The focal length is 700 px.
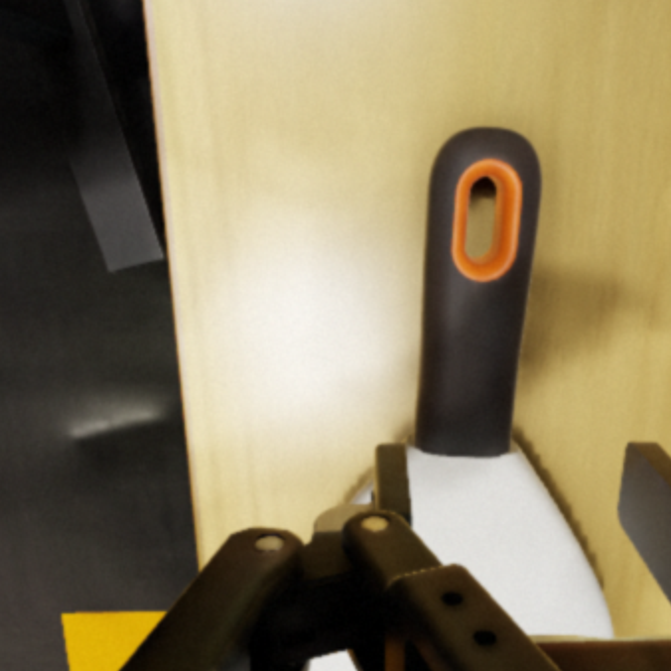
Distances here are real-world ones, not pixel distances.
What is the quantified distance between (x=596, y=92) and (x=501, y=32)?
0.036 meters

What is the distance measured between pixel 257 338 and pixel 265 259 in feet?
0.095

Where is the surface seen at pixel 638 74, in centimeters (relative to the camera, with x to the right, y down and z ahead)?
(9.9, -8.3, 23.3)

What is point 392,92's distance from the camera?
23.9 centimetres

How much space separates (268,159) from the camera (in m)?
0.247

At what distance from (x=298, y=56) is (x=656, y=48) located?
0.376 feet

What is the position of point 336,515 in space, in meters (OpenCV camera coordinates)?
(0.000, 0.036, 0.135)

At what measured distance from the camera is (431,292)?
0.751 feet

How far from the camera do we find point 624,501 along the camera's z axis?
160mm

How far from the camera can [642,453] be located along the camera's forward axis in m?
0.150

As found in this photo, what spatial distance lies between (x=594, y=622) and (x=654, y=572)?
0.132 meters

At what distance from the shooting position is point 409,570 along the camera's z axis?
104 mm

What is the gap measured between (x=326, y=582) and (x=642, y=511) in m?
0.078

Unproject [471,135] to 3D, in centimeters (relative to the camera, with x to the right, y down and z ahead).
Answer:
(4.2, -5.9, 21.9)

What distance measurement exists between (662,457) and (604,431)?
0.117 m

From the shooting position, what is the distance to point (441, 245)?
0.224m

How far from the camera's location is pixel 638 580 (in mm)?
274

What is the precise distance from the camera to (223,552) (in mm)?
113
